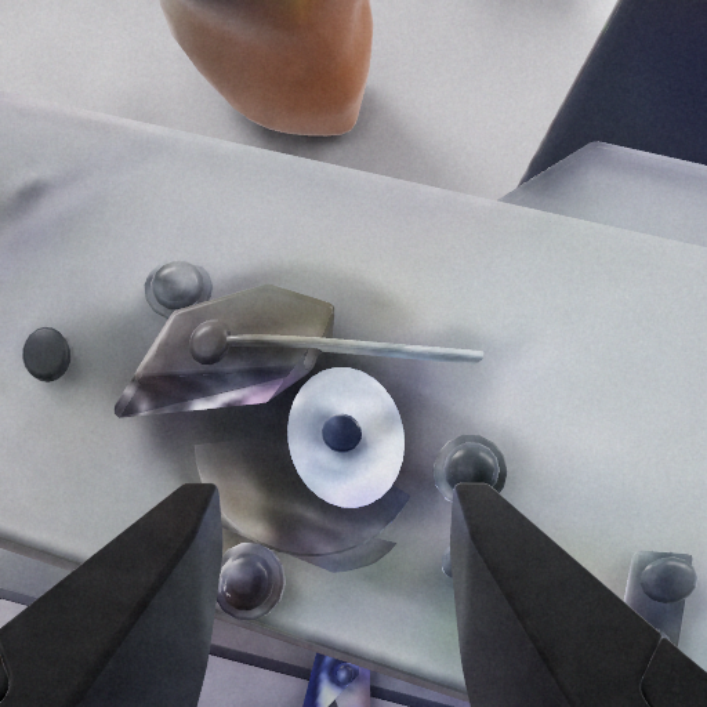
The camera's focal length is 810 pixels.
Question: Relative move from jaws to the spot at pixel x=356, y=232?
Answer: Right by 3 mm, up by 21 mm, forward by 56 mm.

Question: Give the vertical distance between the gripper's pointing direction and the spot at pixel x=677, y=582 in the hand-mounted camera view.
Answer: Down by 26 mm.

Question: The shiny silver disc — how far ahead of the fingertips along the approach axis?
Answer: 17 mm.

